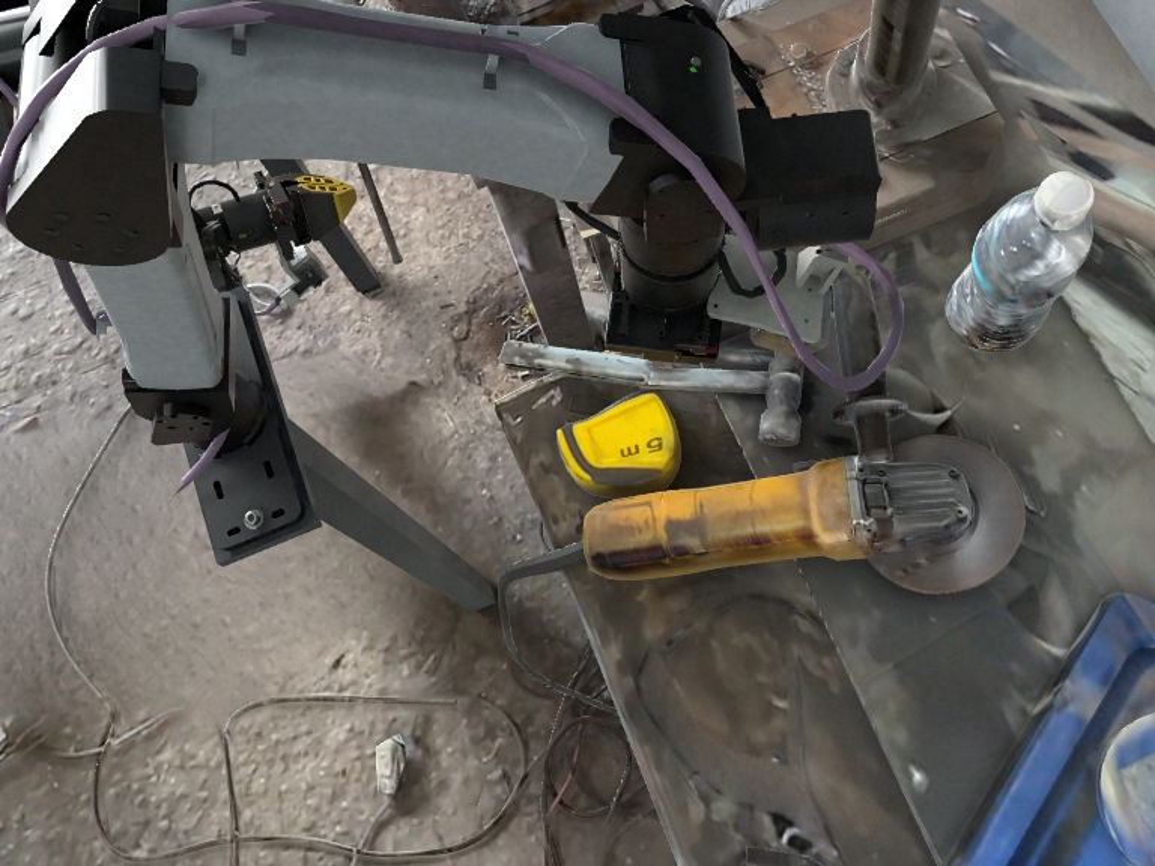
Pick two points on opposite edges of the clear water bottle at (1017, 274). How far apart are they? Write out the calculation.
Real size ~ 6.1 cm
Opposite edges: (973, 251), (1059, 296)
Apparent size = sqrt((1059 - 973)**2 + (296 - 251)**2) = 97 px
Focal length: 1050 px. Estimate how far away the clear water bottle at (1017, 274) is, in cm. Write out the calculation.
Depth = focal length * real size / apparent size = 1050 * 6.1 / 97 = 66.0 cm
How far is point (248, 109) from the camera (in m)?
0.393
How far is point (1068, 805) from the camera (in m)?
0.671
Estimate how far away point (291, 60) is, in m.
0.394
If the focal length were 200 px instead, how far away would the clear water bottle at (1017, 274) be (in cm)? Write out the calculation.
Depth = focal length * real size / apparent size = 200 * 6.1 / 97 = 12.6 cm
